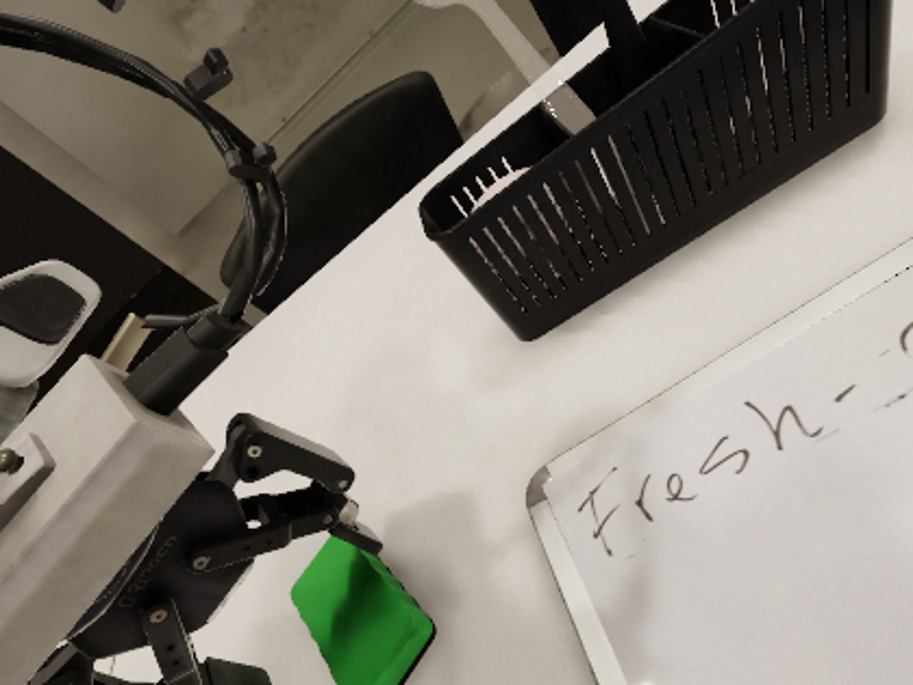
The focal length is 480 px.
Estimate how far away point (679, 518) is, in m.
0.21
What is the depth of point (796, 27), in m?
0.23
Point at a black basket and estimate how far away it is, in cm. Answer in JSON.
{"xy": [716, 72], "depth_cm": 24.2}
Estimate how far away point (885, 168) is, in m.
0.26
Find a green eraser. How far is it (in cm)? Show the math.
Pixel: (370, 623)
Edges: (322, 654), (401, 586)
Apparent span = √((401 - 322)² + (654 - 586)²) = 104 px
True span ≈ 5.7 cm
Depth = focal length · true span / apparent span = 480 · 5.7 / 104 = 26.3 cm
